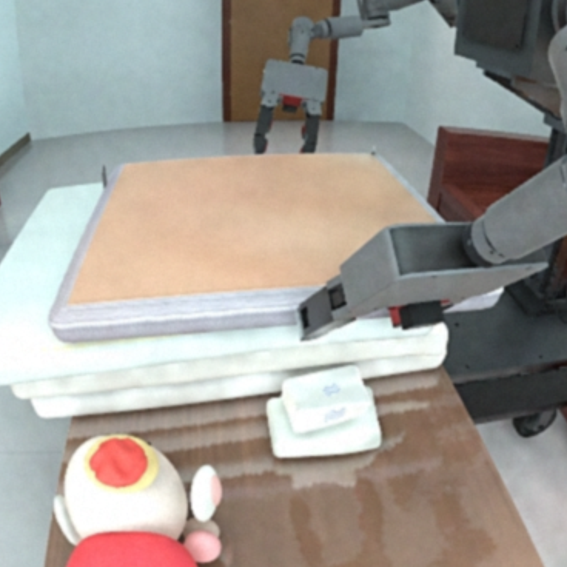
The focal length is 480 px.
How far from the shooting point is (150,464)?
0.540 metres

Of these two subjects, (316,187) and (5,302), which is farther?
(316,187)

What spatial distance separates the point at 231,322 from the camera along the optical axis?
0.652 m

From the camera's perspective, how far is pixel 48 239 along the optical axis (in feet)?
3.076

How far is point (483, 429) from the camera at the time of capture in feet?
4.347

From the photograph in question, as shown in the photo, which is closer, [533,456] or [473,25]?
[473,25]

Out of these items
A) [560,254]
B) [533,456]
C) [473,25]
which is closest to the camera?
[473,25]

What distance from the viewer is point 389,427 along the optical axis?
29.90 inches

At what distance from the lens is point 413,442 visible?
73.0 centimetres

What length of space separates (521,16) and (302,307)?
65.6 centimetres

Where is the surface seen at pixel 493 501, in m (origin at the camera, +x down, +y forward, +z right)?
(0.327, 0.625, 0.317)

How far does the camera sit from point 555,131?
993mm

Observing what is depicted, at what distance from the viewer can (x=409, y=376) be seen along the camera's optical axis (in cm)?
86.3

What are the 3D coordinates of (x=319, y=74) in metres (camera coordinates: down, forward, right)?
(-0.585, 1.259, 0.095)

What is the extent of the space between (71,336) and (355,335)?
41.9 cm

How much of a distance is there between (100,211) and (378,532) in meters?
0.749

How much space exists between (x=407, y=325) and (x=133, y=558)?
37.1cm
